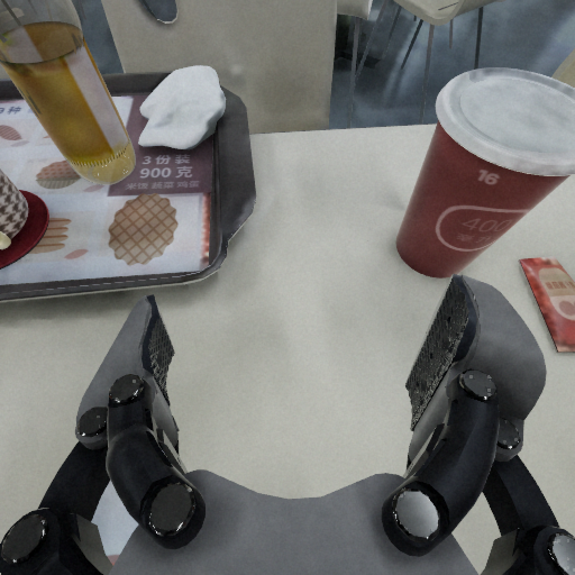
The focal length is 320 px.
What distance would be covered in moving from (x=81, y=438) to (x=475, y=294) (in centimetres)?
10.8

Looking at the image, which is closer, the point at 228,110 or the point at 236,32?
the point at 228,110

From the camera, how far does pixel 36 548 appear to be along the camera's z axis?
63 millimetres

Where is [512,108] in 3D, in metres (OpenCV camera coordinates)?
(0.124, -0.099, 0.178)

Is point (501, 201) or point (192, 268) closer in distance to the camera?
point (501, 201)

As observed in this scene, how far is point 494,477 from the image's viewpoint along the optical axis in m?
0.079

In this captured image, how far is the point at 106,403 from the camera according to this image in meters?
0.087

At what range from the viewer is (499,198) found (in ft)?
0.592

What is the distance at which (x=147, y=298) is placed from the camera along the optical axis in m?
0.116

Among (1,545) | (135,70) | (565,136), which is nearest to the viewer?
(1,545)

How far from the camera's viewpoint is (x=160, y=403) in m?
0.088

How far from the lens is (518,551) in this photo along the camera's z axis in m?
0.065

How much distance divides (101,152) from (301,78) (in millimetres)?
469

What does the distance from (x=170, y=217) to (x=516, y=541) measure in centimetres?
29.0

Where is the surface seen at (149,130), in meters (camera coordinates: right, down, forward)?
(-0.136, -0.155, 0.319)

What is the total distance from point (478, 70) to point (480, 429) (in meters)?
0.219

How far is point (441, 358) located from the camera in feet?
0.326
